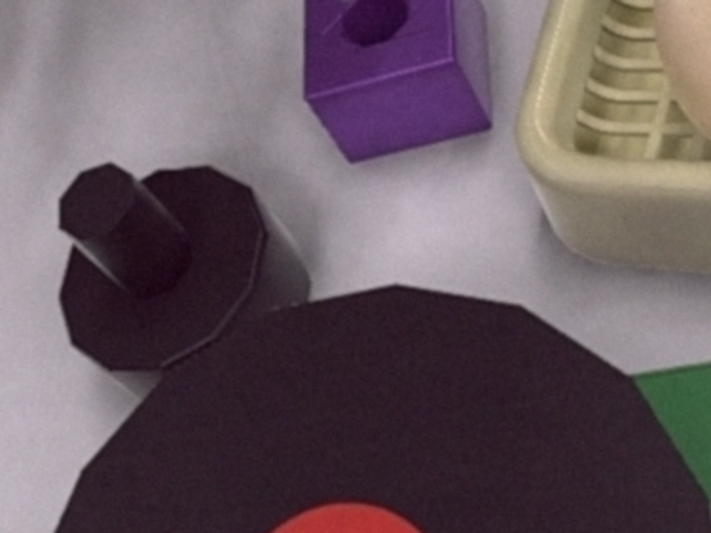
Do you think the point at <666, 109> or the point at <556, 488> is closer to the camera?
the point at <556, 488>
The point at <586, 236> and the point at <29, 416>: which of them is farther from the lens?
the point at <29, 416>
Looking at this photo, is the point at <698, 463> farther from the camera than the point at <54, 450>?
no
What is the distance between the camera and the purple block at pixel <410, 35>? Answer in cm.
about 35.2 centimeters
The point at <40, 480> — depth? Answer in cm.
about 37.1 centimeters
